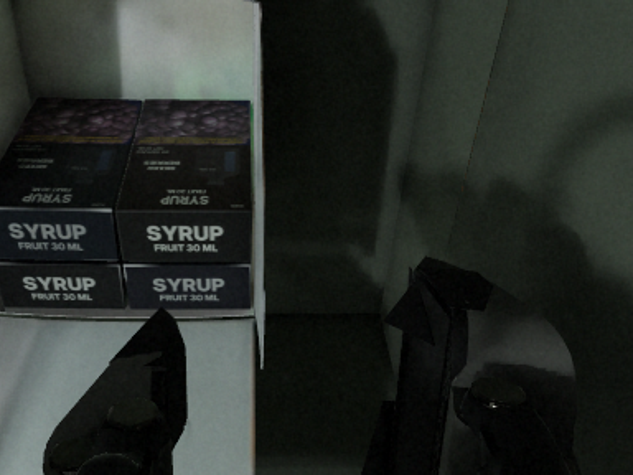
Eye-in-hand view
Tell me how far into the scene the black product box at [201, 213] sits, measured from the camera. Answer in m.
0.243 m
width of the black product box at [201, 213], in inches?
2.0 in
